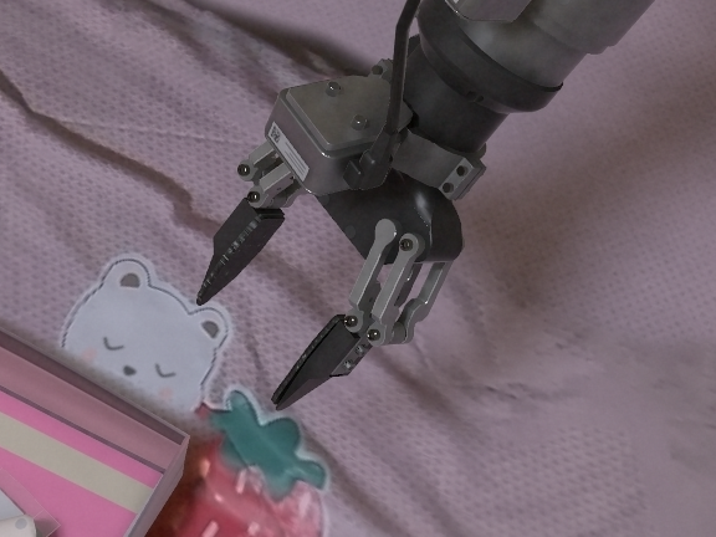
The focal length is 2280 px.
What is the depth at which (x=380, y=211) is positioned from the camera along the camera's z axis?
97.9 cm

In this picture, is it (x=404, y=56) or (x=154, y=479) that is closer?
(x=404, y=56)

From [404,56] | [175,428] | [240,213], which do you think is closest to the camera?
[404,56]

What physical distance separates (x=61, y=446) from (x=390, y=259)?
0.810 feet

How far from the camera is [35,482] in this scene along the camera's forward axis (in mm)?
1127

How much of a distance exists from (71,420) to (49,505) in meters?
0.05

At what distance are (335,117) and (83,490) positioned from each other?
0.29m

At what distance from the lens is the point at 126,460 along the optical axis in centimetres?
113.5

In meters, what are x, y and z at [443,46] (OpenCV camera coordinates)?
(0.035, -0.091, 0.931)

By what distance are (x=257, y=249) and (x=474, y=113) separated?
0.469 ft

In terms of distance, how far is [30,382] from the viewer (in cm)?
114.2

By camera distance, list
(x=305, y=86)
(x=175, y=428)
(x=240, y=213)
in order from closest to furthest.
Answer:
(x=305, y=86)
(x=240, y=213)
(x=175, y=428)

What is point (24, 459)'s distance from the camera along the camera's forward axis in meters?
1.13

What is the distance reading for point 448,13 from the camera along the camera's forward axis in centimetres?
94.0

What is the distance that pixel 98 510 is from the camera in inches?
44.14

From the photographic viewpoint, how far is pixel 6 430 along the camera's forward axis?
3.740 feet

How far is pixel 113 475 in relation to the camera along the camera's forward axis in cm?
113.1

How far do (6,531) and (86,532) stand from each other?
0.164 ft

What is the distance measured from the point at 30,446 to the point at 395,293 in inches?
10.07

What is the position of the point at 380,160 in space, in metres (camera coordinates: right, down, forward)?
(0.009, -0.043, 0.914)

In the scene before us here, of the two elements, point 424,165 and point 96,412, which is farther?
point 96,412

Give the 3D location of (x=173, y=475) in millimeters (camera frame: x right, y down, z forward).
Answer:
(-90, 101, 1114)

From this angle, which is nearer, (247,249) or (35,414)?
(247,249)
